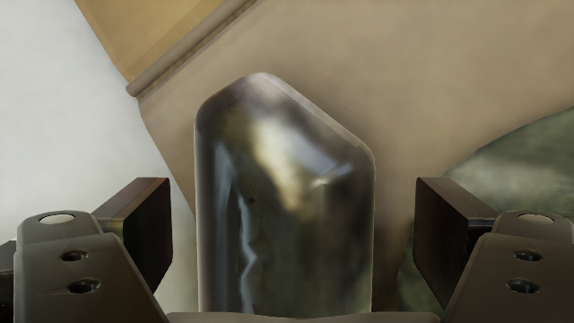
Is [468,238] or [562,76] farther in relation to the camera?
[562,76]

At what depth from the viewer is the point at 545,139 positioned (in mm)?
136

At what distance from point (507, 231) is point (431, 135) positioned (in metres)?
0.083

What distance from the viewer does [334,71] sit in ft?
0.565

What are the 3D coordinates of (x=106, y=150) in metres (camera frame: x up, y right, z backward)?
(0.004, -0.067, -0.195)

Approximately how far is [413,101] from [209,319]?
4.71 inches

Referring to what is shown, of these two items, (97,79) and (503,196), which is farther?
(97,79)

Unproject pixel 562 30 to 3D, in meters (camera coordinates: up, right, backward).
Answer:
(0.035, 0.073, -0.140)

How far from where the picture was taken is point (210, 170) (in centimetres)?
14.4

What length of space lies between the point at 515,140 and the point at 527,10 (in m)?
0.036

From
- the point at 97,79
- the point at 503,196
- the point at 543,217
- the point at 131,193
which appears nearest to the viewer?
the point at 543,217

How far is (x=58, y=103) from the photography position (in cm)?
19.2

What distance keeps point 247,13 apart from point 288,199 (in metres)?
0.083

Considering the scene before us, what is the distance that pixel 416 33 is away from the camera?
159 mm

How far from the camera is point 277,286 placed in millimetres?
141

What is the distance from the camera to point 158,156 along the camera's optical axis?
0.682 ft

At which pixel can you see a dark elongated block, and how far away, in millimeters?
(294,178), 135 millimeters

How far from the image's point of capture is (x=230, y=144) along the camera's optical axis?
13.9cm
